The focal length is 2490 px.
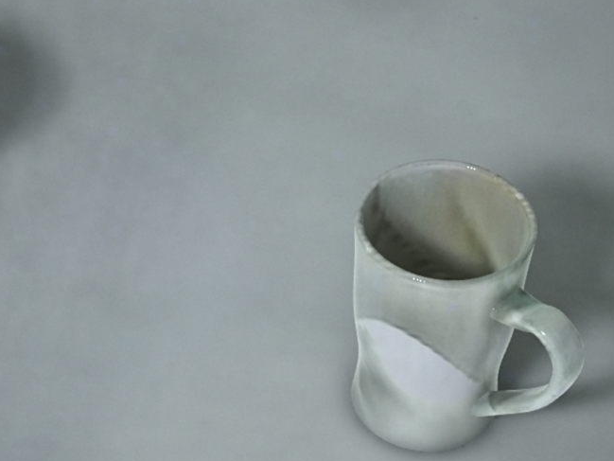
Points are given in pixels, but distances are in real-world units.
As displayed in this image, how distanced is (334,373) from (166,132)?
0.166 metres

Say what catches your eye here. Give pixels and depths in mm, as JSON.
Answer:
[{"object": "white mug", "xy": [426, 299], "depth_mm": 959}]

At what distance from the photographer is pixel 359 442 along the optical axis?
1.029m

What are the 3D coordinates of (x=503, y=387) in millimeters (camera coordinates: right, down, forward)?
(83, 66, 1055)

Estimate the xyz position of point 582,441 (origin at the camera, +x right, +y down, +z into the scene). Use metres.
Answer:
(0.114, 0.087, 1.036)

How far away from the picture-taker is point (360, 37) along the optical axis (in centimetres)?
121.5

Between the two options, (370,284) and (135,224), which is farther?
(135,224)

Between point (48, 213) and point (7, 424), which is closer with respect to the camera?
point (7, 424)

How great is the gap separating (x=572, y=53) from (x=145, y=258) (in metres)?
0.251

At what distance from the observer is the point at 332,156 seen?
1153 millimetres

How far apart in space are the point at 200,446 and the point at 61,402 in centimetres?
6.2

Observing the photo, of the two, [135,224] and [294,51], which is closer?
[135,224]

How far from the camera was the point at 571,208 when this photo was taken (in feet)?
3.727

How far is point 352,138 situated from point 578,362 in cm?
23.2

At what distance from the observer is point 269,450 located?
3.359 ft

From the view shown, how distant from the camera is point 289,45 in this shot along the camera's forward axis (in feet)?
3.963

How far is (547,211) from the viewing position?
1134mm

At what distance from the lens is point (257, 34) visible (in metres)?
1.213
